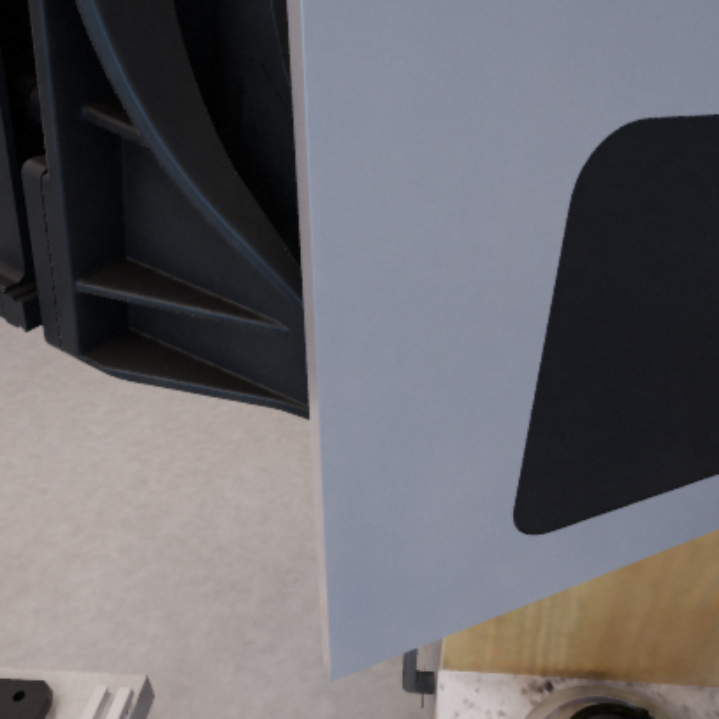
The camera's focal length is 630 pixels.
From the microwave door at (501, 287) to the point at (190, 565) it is 127 centimetres.
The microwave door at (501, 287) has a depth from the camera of 14 centimetres.
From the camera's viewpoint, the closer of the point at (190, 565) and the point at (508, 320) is the point at (508, 320).
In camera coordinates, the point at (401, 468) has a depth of 15 centimetres.
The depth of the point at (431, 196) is 12 centimetres.
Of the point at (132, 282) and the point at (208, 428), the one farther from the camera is the point at (208, 428).
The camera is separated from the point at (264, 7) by 16 centimetres.
